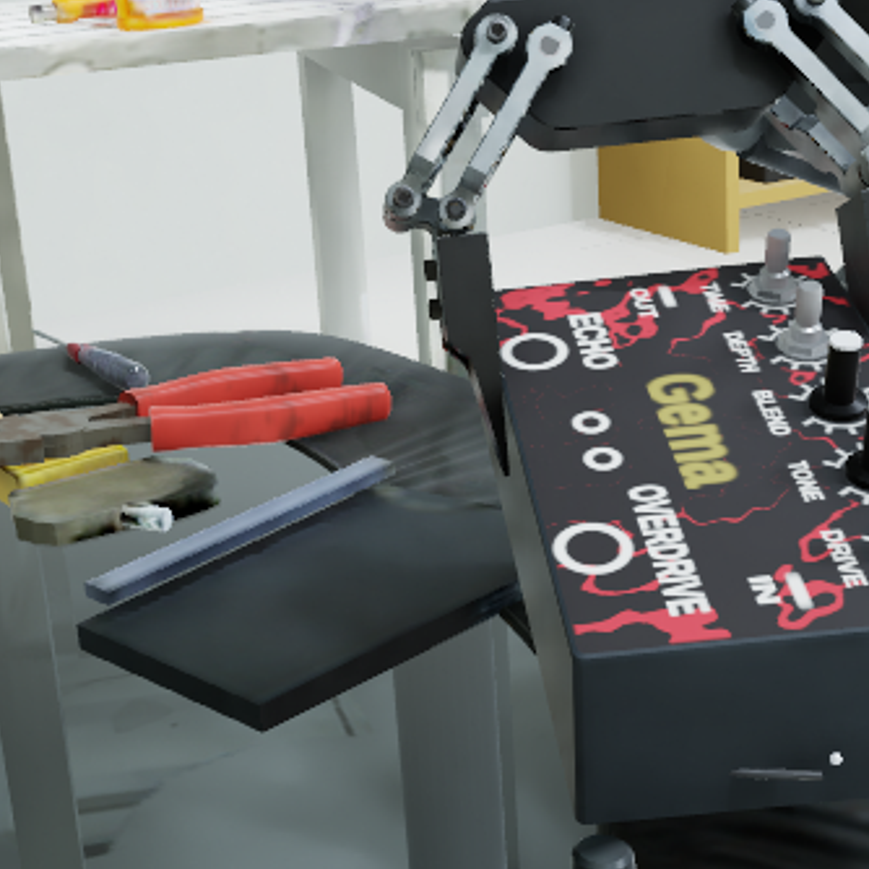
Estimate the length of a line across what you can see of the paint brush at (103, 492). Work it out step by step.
True size: about 7.7 cm
Opposite edges: (10, 507), (215, 475)
Apparent size = sqrt((215 - 10)^2 + (507 - 475)^2) = 207 px
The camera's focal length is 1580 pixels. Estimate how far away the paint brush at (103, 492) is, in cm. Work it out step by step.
Depth = focal length * true size / apparent size = 1580 * 7.7 / 207 = 58.8 cm
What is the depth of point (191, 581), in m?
0.51
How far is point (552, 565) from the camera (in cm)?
33.1
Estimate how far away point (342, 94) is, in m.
1.36
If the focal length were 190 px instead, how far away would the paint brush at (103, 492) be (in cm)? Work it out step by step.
Depth = focal length * true size / apparent size = 190 * 7.7 / 207 = 7.1 cm
